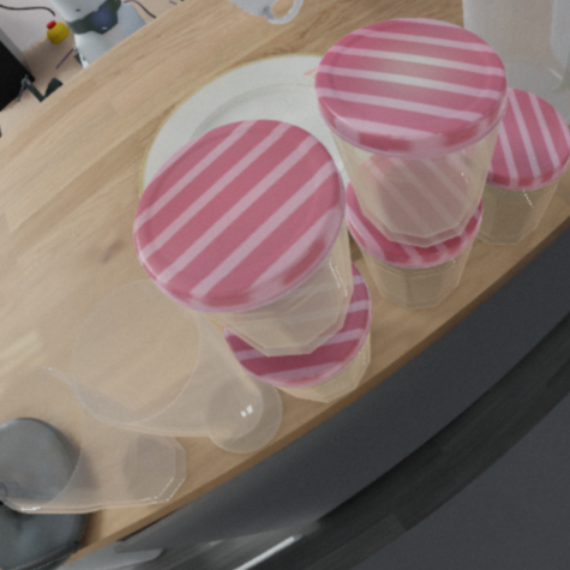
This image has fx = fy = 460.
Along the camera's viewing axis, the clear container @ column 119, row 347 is 24cm out.
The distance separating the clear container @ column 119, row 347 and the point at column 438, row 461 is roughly 106cm.
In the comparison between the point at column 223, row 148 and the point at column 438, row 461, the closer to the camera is the point at column 223, row 148.
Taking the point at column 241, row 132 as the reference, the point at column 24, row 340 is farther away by 23cm.
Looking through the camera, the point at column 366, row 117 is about 17cm away.
